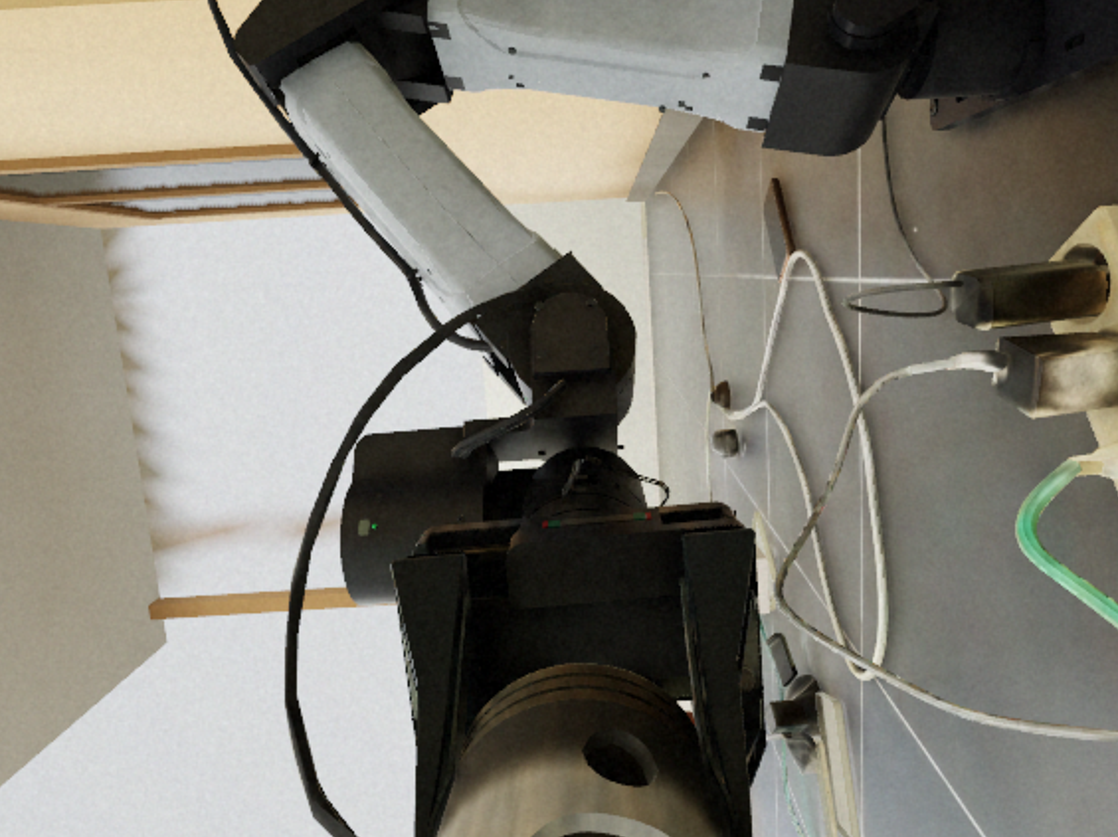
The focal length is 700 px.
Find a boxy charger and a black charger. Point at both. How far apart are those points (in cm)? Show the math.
Boxy charger: at (1063, 372), depth ≈ 30.1 cm
Black charger: at (1018, 293), depth ≈ 32.0 cm
Offset in the image plane ≈ 3.7 cm
Depth offset = 32.0 − 30.1 = 1.9 cm
Straight-line distance = √(offset in the image plane² + depth offset²) = √(3.7² + 1.9²) = 4.2 cm
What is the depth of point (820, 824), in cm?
95.7
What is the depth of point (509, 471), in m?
0.331
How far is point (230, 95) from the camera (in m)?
1.261
